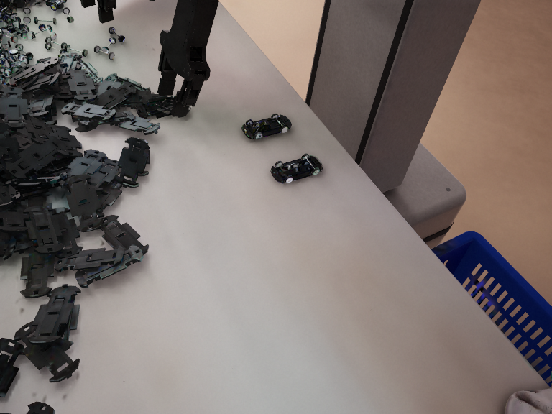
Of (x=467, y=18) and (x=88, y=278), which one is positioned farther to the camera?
(x=467, y=18)

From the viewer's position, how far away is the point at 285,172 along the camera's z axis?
2.045 feet

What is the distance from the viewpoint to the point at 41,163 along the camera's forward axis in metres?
0.577

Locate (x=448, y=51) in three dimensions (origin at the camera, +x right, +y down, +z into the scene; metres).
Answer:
(0.306, -0.276, 0.936)

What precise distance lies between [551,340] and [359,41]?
25.27 inches

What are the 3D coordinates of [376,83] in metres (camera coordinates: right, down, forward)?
(0.181, -0.220, 0.945)

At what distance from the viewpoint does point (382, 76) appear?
3.031 ft

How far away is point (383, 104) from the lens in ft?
3.125

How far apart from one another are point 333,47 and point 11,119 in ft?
2.060

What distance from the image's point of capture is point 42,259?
0.512 metres

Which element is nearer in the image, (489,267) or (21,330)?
(21,330)

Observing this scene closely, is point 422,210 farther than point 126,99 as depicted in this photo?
Yes

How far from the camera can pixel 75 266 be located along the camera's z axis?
0.506 meters

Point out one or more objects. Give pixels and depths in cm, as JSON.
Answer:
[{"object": "blue plastic crate", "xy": [466, 246], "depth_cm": 105.3}, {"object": "black chassis", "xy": [150, 111], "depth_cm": 67.0}]

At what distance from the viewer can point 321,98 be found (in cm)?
111.9

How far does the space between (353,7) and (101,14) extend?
0.446m

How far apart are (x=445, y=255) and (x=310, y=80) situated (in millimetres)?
460

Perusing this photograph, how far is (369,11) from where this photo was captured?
0.901 meters
